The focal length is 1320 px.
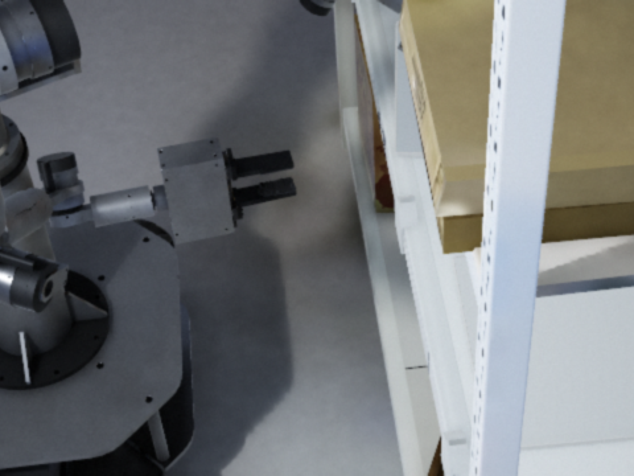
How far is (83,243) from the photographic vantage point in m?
2.289

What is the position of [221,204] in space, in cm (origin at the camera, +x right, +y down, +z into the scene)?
(-13.0, -4.6, 178.4)

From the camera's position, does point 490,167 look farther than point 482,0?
No

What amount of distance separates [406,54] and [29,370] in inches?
41.92

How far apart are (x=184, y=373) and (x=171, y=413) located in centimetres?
8.4

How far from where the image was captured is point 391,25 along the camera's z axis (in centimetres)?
202.4

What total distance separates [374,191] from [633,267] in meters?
1.464

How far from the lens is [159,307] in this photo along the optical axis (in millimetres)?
2180

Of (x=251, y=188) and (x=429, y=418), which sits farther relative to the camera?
(x=429, y=418)

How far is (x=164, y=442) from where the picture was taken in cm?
213.0

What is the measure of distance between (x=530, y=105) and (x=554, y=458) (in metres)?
0.684

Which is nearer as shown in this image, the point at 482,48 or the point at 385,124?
the point at 482,48

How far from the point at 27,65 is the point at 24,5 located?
0.181ft

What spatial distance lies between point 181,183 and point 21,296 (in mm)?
346

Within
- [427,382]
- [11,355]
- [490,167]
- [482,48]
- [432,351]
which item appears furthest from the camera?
[427,382]

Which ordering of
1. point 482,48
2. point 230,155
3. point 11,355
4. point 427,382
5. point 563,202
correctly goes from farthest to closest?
point 427,382 → point 11,355 → point 230,155 → point 482,48 → point 563,202

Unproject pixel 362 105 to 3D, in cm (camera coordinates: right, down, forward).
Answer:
(9.0, -26.1, 258.6)

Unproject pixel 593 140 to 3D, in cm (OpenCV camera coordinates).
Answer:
(23.1, -8.1, 109.1)

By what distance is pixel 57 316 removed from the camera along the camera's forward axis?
209.3cm

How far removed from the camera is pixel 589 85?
44.89 inches

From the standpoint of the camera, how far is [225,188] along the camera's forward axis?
1.765m

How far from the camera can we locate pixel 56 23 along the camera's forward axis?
124.3 cm

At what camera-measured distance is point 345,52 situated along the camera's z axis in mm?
2693
